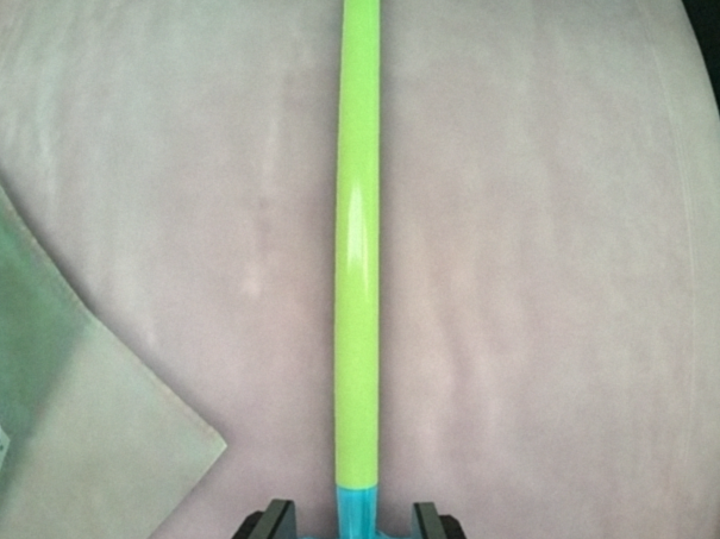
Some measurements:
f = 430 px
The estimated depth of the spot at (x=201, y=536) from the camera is 18.0 centimeters.
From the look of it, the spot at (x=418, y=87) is 20.1 centimeters from the camera.
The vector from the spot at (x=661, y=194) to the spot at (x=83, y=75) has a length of 34.9 centimeters.
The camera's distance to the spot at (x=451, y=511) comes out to 17.7 centimeters.
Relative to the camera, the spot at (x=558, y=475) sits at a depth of 17.7 centimeters.
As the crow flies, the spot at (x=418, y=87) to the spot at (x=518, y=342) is 13.3 centimeters.
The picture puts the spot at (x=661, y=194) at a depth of 19.0 centimeters.
